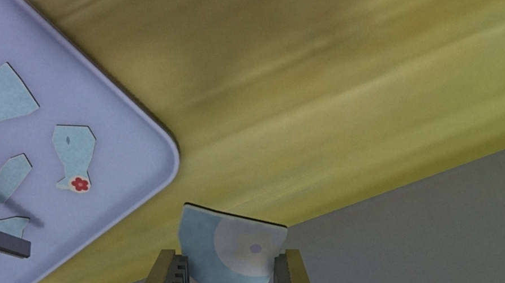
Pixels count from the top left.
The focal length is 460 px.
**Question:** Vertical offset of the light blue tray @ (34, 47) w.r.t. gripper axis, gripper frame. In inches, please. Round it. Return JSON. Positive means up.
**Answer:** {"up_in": 2}

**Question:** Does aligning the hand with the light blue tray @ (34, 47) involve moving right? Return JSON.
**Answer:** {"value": false}

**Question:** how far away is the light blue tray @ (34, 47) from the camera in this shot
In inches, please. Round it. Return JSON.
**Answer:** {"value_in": 11}

